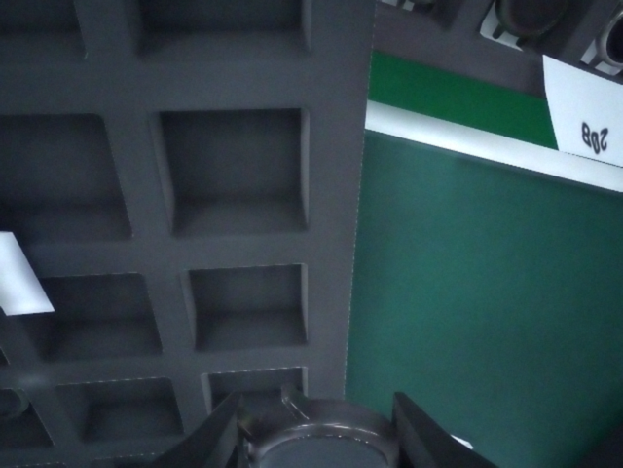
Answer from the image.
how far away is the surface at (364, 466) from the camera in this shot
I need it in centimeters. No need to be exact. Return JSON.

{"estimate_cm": 15}

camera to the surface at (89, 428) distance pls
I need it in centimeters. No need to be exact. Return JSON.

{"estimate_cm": 30}

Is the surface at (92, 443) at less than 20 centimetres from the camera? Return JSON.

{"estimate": false}

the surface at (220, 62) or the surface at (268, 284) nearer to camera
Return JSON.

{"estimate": "surface at (220, 62)"}

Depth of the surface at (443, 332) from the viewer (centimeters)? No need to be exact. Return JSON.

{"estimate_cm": 34}

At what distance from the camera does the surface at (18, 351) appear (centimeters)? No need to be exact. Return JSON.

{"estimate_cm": 24}

